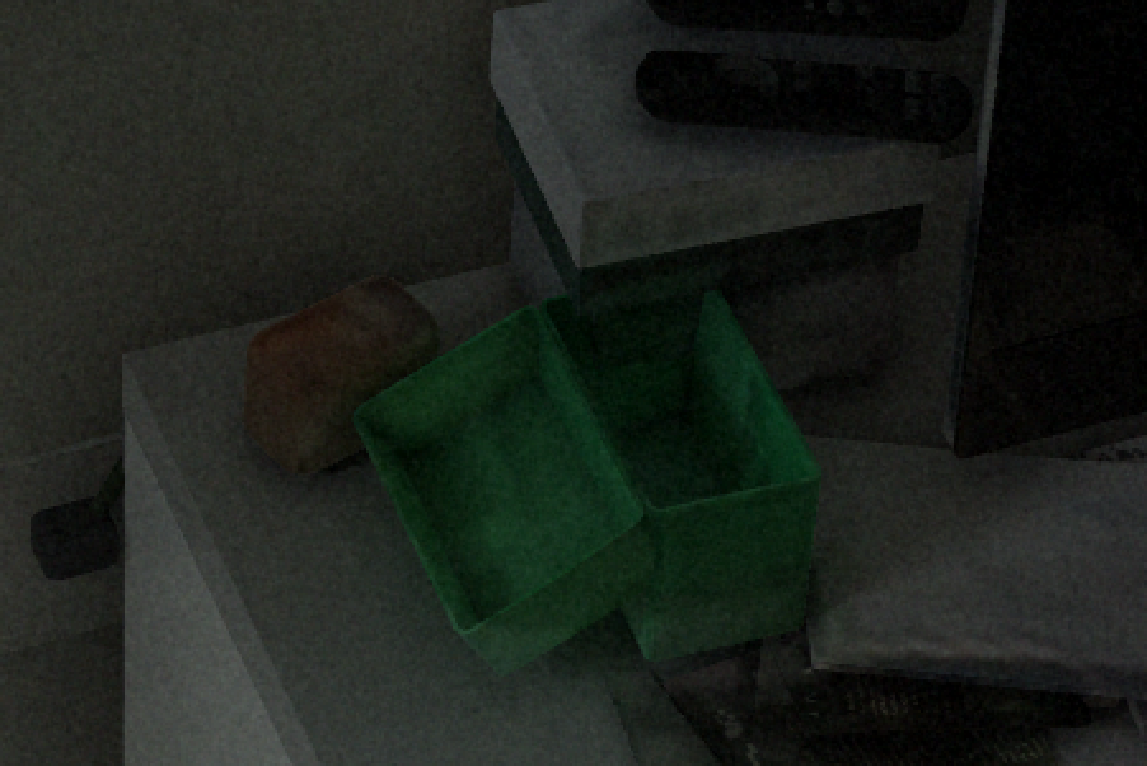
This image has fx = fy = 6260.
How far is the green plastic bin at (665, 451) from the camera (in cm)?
244.1
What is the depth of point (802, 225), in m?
2.457
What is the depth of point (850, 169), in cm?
244.2
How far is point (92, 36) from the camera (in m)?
2.416
